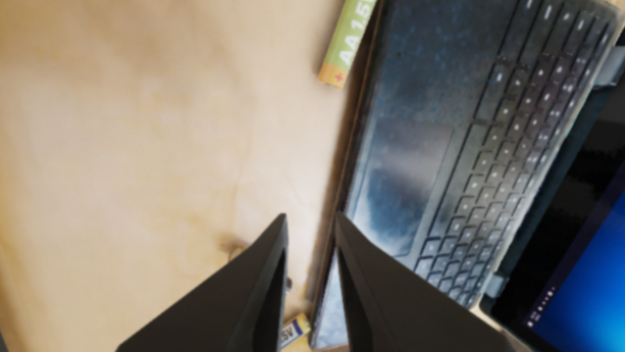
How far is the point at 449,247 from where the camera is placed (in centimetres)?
22.7

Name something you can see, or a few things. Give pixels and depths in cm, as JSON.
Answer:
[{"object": "green battery", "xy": [343, 35], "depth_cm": 12.8}, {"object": "aa battery", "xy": [294, 328], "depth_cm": 20.4}]

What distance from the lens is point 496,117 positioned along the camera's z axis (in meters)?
0.18

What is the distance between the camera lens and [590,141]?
219 millimetres

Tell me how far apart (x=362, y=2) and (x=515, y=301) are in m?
0.32

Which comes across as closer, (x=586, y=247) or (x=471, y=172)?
(x=471, y=172)

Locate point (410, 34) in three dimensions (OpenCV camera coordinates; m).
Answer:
(0.052, -0.076, 0.138)

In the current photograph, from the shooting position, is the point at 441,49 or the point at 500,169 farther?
the point at 500,169

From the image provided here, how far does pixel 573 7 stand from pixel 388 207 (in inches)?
6.97

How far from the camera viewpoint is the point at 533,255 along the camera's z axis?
10.04 inches

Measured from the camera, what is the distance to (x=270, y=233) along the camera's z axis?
0.295 ft

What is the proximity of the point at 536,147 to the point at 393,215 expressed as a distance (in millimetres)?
141

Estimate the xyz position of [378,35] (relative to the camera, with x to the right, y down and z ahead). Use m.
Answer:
(0.035, -0.075, 0.136)

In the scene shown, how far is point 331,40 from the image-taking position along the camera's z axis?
0.13 metres

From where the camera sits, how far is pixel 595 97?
0.22m

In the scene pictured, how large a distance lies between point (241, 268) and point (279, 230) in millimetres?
27

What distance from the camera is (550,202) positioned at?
243 millimetres

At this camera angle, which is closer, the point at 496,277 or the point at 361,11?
the point at 361,11
